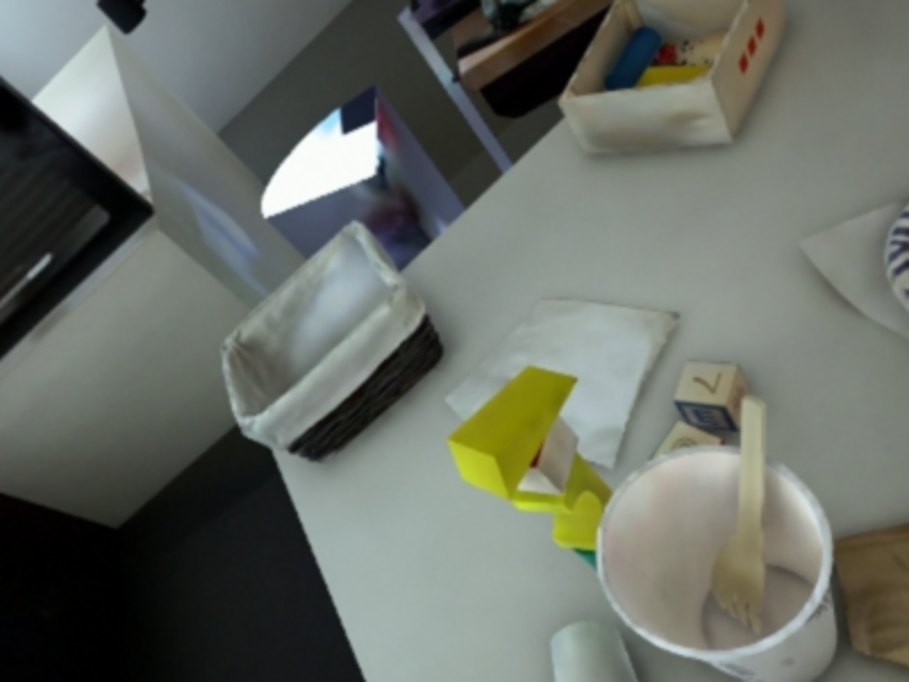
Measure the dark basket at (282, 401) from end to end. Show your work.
True span ≈ 17.7 cm
Endpoints: (241, 430), (406, 282)
Apparent span = sqrt((406 - 241)^2 + (430 - 282)^2) = 222 px
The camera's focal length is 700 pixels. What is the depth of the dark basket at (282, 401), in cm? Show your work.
Distance = focal length * true span / apparent span = 700 * 17.7 / 222 = 55.8 cm
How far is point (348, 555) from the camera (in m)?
0.544
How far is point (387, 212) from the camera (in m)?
1.059
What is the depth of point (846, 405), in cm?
38.9
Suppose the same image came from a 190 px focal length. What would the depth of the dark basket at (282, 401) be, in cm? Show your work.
Distance = focal length * true span / apparent span = 190 * 17.7 / 222 = 15.1 cm
